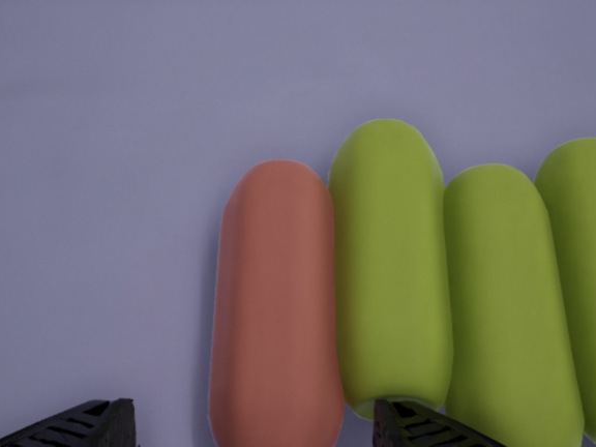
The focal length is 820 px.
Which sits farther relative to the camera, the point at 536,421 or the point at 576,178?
the point at 576,178

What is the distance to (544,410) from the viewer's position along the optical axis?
0.116 metres

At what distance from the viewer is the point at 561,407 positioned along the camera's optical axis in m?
0.116

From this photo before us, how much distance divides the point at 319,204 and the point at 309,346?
0.086 feet

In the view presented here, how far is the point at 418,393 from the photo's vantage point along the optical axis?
0.395ft

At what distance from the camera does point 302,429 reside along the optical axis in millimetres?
116

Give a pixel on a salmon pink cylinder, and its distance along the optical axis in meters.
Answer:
[298,394], 0.117 meters

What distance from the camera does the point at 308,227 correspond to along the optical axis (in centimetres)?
13.2

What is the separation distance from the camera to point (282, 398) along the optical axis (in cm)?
11.7

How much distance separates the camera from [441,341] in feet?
0.404

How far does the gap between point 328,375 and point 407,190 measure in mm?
34

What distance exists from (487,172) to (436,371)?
37 mm

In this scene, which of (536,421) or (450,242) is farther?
(450,242)

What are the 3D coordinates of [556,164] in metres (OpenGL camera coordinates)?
(0.045, 0.010, -0.143)

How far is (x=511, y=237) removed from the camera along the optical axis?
0.429 ft

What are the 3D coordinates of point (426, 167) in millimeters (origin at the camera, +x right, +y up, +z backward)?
(22, 10, -140)

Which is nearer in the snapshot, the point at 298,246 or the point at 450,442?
the point at 450,442

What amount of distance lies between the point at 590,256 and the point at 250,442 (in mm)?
60
